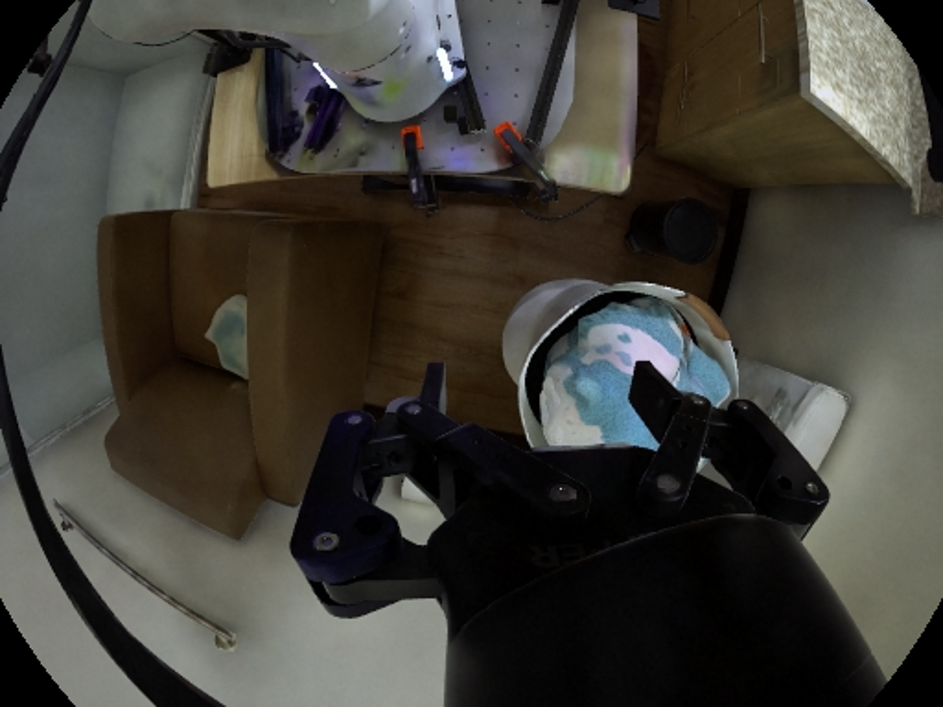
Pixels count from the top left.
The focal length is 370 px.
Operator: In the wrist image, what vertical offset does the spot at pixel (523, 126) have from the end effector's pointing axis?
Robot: Up 184mm.
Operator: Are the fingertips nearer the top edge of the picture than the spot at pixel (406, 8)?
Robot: No.
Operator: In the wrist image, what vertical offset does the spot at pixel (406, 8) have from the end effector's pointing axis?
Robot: Up 266mm.
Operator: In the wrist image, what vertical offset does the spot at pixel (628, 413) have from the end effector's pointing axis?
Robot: Down 203mm.
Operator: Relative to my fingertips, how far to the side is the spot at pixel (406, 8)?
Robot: Left 87mm.
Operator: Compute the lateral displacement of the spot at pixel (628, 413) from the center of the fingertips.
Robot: Right 202mm.
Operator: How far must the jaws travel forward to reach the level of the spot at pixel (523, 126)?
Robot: 341mm.
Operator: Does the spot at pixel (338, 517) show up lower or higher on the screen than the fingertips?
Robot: Lower.
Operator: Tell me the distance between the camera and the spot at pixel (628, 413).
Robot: 497mm.
